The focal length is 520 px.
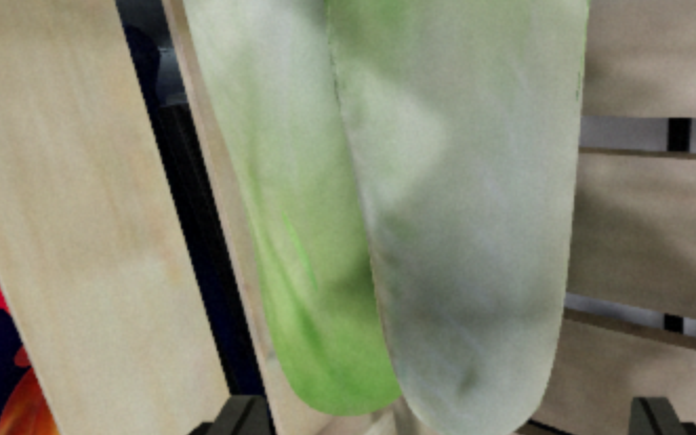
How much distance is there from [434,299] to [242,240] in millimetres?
128

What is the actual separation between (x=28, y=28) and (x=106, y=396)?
0.136 metres

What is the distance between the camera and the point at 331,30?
5.88 inches

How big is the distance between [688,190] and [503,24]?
9.2 cm

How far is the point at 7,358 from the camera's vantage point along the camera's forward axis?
53.8 centimetres

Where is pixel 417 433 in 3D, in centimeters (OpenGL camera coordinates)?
(4.6, -12.7, -31.7)

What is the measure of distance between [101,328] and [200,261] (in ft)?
0.270

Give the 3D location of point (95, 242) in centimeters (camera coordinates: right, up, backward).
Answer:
(-8.8, -0.8, -21.9)

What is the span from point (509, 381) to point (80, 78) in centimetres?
18.4

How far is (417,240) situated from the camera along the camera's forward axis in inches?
6.10

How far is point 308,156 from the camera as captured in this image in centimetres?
19.2

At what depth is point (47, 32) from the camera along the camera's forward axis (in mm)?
197

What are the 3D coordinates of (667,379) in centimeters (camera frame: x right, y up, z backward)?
(12.7, -6.4, -18.7)

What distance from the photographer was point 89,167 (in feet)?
0.700

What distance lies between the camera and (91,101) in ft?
0.690

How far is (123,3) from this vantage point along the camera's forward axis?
1.963 feet

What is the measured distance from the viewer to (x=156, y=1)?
0.594 metres
